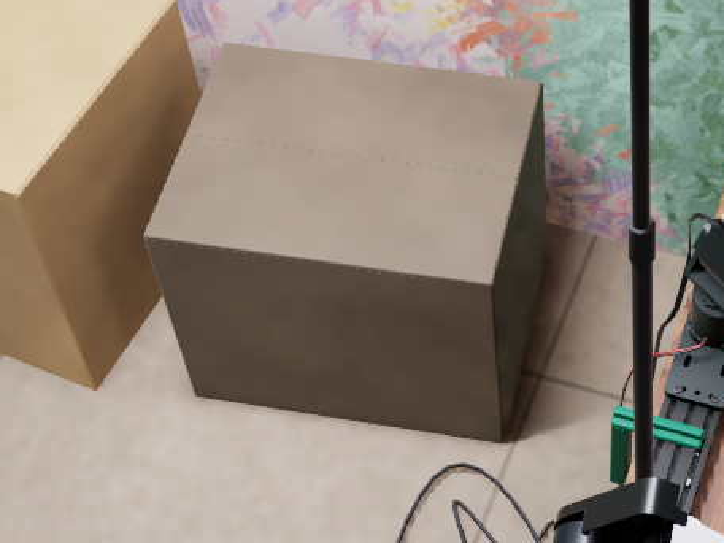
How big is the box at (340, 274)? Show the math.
Physical size ≈ 55.9 cm
Edges: (319, 415), (374, 60)
Apparent size = √((374 − 319)² + (415 − 60)²) = 359 px
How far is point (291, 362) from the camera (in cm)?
256.4
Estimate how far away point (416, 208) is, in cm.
239.3
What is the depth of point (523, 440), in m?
2.632
